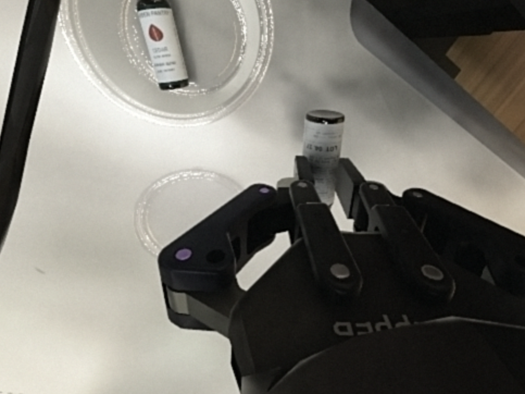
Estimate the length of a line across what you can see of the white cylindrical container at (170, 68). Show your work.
Real size ≈ 2.3 cm
Edge pixels: (144, 35), (175, 26)
Size in the image = √((175 - 144)² + (35 - 26)²) = 32 px
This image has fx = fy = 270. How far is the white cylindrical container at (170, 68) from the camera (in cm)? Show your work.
Distance = focal length · real size / size in the image = 270 · 2.3 / 32 = 19.4 cm
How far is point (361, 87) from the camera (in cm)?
26.7
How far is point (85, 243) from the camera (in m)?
0.276
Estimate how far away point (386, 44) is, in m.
0.258
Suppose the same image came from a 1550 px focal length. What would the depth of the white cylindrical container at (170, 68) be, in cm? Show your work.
Distance = focal length · real size / size in the image = 1550 · 2.3 / 32 = 111.4 cm
